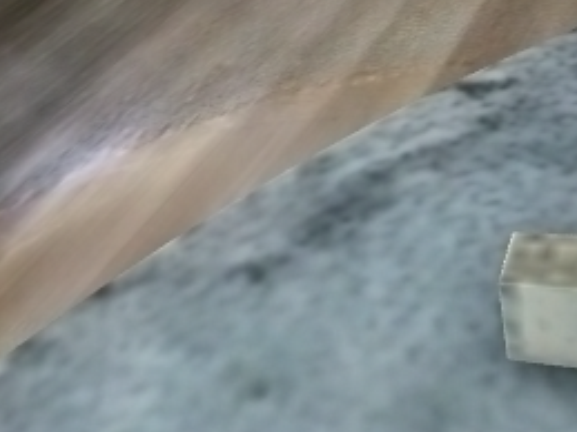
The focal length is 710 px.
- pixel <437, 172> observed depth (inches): 8.0
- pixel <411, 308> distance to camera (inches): 6.6
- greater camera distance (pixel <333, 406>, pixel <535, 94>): pixel <535, 94>
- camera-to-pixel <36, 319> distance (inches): 56.3
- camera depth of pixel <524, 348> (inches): 5.6
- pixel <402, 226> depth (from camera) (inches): 7.5
